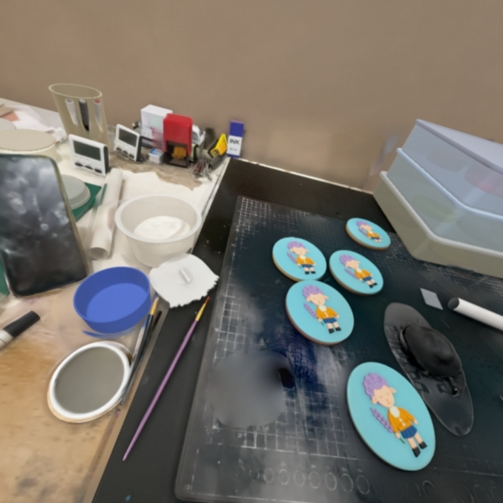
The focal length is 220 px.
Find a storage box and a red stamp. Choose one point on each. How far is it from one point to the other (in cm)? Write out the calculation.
Storage box: at (451, 165), depth ≈ 42.1 cm
Red stamp: at (179, 133), depth ≈ 50.5 cm
Difference across the image ≈ 55.5 cm
Depth difference = 50.5 − 42.1 = 8.4 cm
Total distance = √(difference across the image² + depth difference²) = √(55.5² + 8.4²) = 56.1 cm
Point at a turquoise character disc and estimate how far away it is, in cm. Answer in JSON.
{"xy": [409, 429], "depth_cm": 22.9}
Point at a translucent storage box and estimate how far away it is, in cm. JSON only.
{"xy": [405, 228], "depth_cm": 50.4}
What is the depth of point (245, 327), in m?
0.28
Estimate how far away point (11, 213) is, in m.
0.26
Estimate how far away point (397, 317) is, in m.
0.34
